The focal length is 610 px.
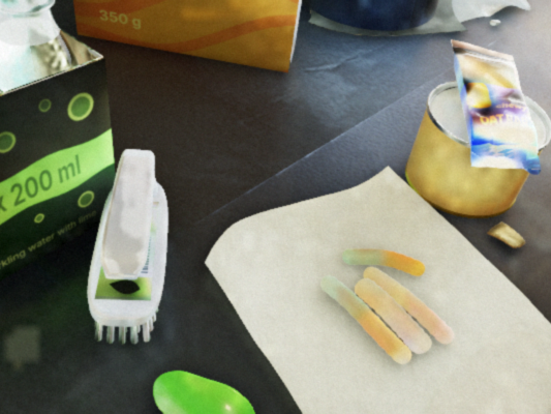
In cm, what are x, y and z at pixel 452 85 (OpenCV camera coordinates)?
(12.7, -8.8, 44.0)

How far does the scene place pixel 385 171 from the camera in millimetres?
437

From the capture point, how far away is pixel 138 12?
1.696 feet

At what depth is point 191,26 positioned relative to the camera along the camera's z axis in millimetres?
518

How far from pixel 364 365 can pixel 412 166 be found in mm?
166

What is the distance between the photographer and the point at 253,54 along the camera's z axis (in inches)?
20.76

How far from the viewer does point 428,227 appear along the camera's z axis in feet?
1.34

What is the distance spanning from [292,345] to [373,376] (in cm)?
4.7

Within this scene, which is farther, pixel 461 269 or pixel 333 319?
pixel 461 269

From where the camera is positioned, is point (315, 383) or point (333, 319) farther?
point (333, 319)

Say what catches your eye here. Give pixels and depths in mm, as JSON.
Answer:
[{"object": "packet", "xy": [499, 125], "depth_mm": 378}, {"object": "small tan fragment", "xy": [510, 233], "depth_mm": 416}, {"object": "gummy worm", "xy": [398, 351], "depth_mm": 330}]

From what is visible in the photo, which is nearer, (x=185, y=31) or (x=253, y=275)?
(x=253, y=275)

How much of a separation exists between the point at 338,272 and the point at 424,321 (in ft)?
0.19

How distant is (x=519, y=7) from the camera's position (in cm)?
67.3

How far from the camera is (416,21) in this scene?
2.001 ft

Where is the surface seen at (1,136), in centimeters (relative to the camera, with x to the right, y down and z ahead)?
(-13.1, -3.4, 29.1)

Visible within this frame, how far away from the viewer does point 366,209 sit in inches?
16.22

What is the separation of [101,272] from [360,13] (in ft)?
1.28
